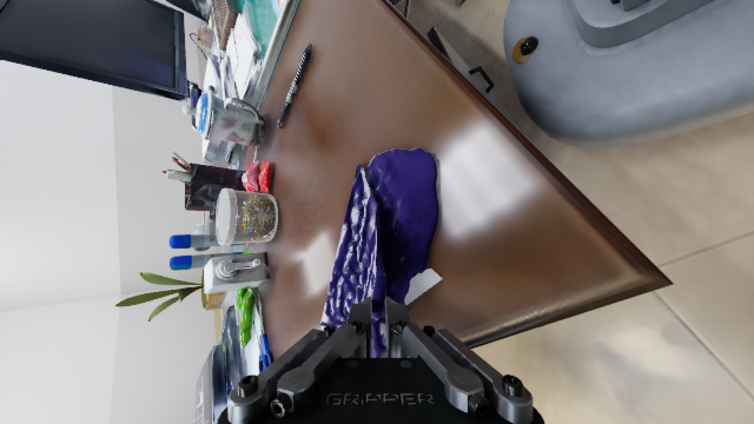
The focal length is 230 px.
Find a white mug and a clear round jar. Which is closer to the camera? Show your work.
White mug: pixel (250, 127), depth ≈ 44.7 cm
Clear round jar: pixel (265, 217), depth ≈ 40.1 cm
Compare the depths: 40.1 < 44.7
Closer to the camera: clear round jar
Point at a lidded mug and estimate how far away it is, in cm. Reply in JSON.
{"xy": [203, 104], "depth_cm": 39.9}
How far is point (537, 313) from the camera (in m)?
0.143
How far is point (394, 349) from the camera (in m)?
0.114
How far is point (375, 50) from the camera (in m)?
0.258
